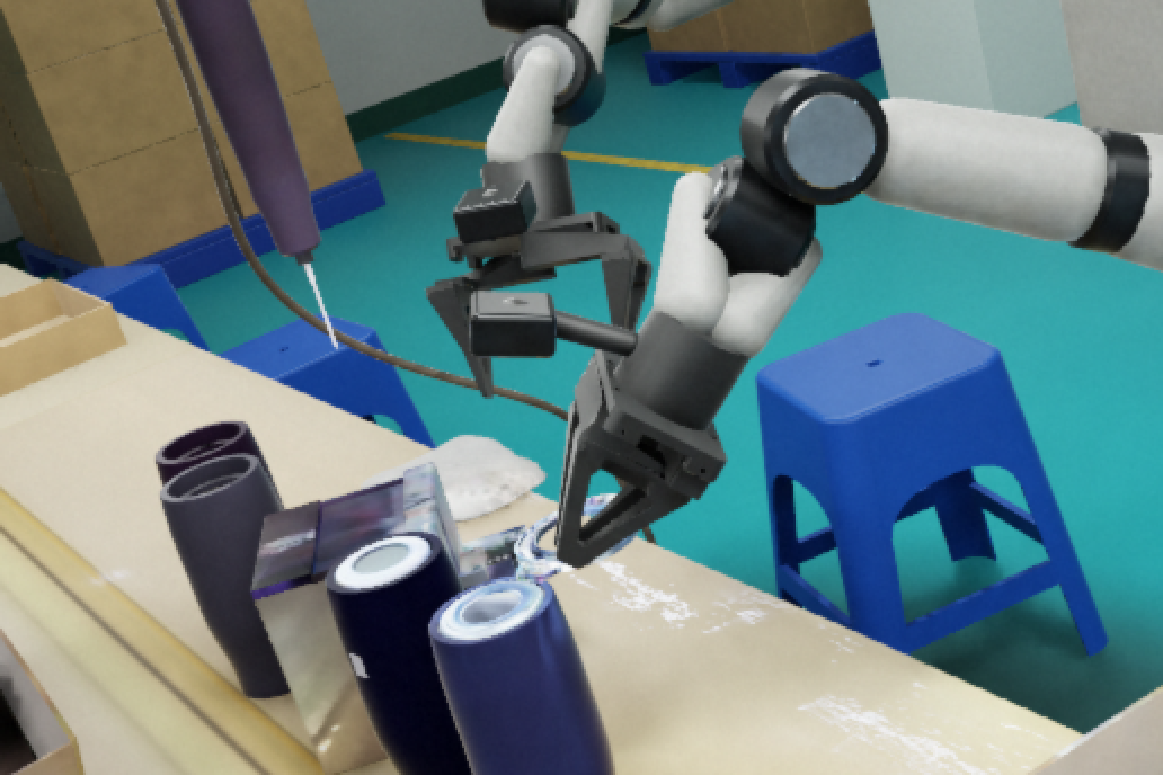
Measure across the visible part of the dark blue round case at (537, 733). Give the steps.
Real size ≈ 7.9 cm
Edge pixels: (466, 758), (601, 712)
Size in pixels = √((601 - 466)² + (758 - 712)²) = 143 px
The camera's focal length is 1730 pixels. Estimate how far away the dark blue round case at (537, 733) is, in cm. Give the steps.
Distance = focal length · real size / size in pixels = 1730 · 7.9 / 143 = 95.6 cm
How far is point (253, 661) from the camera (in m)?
1.280
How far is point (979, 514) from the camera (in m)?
2.685
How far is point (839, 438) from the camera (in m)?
2.235
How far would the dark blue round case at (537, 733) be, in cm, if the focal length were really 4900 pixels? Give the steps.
Distance = focal length · real size / size in pixels = 4900 · 7.9 / 143 = 270.7 cm
